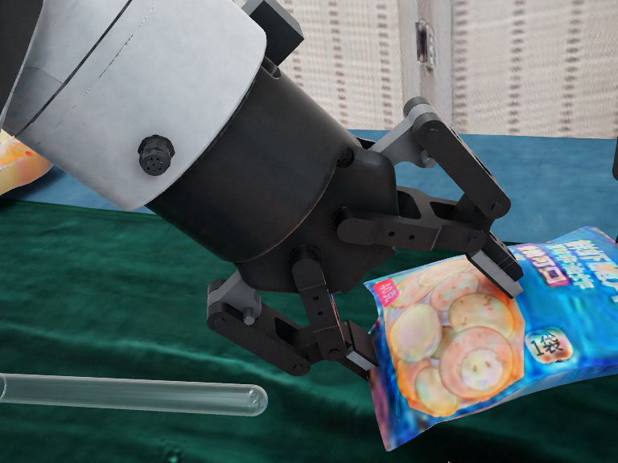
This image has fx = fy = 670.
**Please tell me the depth of the surface at 447,354 as seen from the camera. Round it.**
31 centimetres

**Work out how far the glass tube at 226,403 is from the camera's viewpoint. Round it.**
42 centimetres

**Tell which is farther away: the surface at 72,94 or the surface at 369,237.**
the surface at 369,237

**Does the gap between the lens and the surface at 421,293 exceed 70 centimetres?**
no

**Give an estimate of the distance between the glass tube at 226,403 and the surface at 14,25. Round it.**
31 centimetres

**the camera and the surface at 236,22 more than 10 centimetres apart?**
yes

**From where this photo was taken, how far away is the surface at 543,341? Round it.**
31 centimetres

